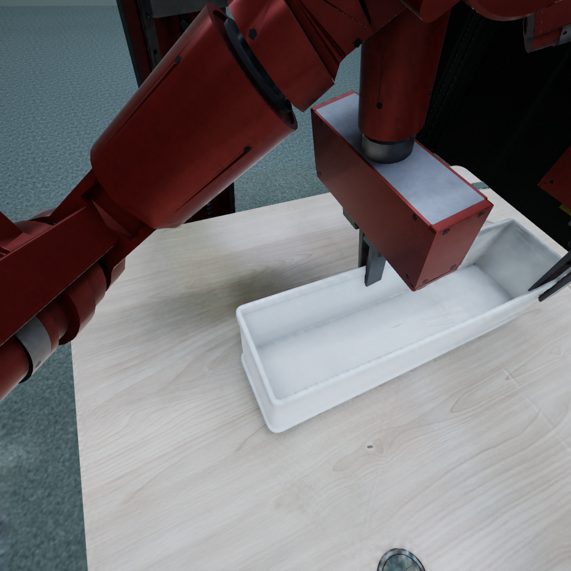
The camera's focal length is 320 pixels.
Report the depth value at the spot at (258, 17).
a) 12 cm
b) 7 cm
=> a
Any idea how far the spot at (261, 393) is from the spot at (258, 17)?
a) 30 cm
b) 65 cm
=> a
How far back from the lens is the spot at (443, 490)?
a) 22 cm
b) 34 cm
=> b
Is it the spot at (286, 249) or the spot at (503, 127) that's closer to the camera?
a) the spot at (286, 249)
b) the spot at (503, 127)
=> a
camera distance: the spot at (276, 227) less than the spot at (261, 393)?
a) Yes
b) No
=> b
The spot at (79, 401) — depth?
a) 67 cm
b) 19 cm
c) 36 cm
d) 125 cm
=> c
I need the actual distance from the spot at (276, 227) to the spot at (443, 490), not the on-screen one.
a) 28 cm
b) 42 cm
=> b
